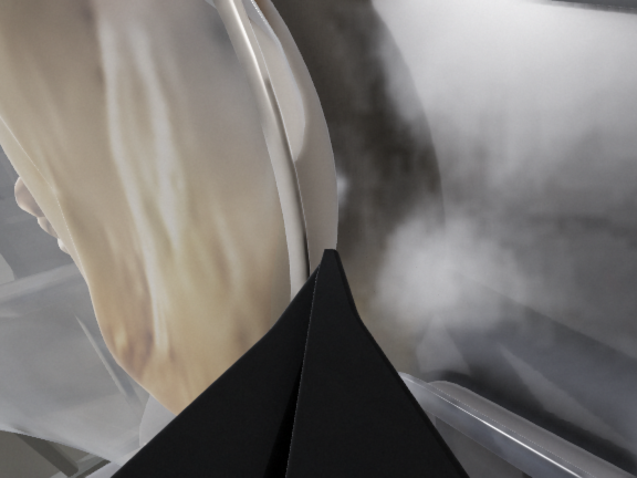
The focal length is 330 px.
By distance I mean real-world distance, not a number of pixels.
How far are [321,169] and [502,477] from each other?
4.67 inches

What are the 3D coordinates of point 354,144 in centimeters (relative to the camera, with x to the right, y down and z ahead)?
(1.3, -3.3, 11.1)

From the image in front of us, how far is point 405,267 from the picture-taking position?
111 millimetres

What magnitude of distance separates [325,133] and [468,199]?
0.05 metres

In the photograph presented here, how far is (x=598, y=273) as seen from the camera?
0.207 ft

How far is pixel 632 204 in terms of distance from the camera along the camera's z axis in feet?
0.18

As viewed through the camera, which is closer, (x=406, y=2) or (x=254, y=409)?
(x=254, y=409)

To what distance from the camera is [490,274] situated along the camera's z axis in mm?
85

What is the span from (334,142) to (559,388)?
10.2 cm

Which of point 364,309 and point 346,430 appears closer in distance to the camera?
point 346,430

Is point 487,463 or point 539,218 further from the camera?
point 487,463

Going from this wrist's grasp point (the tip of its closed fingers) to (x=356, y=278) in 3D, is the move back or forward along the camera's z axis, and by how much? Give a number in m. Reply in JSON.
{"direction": "forward", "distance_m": 0.047}

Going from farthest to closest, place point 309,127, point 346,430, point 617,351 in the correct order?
1. point 309,127
2. point 617,351
3. point 346,430

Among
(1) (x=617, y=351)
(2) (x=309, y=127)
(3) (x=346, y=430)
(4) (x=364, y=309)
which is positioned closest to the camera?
(3) (x=346, y=430)

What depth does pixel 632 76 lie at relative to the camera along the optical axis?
5.0 cm

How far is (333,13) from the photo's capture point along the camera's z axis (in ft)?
0.33

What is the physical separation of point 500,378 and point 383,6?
0.11 meters

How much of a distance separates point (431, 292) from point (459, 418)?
37 mm

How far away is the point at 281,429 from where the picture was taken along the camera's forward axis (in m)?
0.04

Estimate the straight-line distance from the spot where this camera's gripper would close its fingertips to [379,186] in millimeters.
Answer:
37

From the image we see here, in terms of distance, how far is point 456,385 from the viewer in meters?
0.11

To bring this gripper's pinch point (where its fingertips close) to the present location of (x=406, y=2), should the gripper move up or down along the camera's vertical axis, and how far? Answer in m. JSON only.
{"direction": "up", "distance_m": 0.068}

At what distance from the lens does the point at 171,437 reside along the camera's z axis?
37 mm

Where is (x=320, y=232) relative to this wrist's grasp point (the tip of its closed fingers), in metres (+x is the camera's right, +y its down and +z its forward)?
(-0.003, -0.011, 0.011)

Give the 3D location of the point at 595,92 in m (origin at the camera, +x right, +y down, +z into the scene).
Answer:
(0.051, -0.027, 0.054)

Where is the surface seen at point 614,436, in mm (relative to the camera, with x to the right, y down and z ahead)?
(72, 48, 71)

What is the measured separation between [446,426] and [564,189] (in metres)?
0.10
